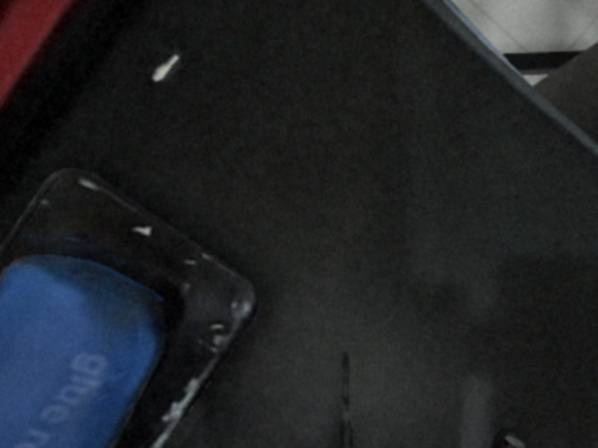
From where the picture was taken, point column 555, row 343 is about 107 millimetres away.
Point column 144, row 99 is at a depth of 121 millimetres.
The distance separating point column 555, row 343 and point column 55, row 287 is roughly 155 millimetres.
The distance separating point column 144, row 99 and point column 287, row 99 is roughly 47 millimetres.
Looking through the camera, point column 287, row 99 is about 117 millimetres away.
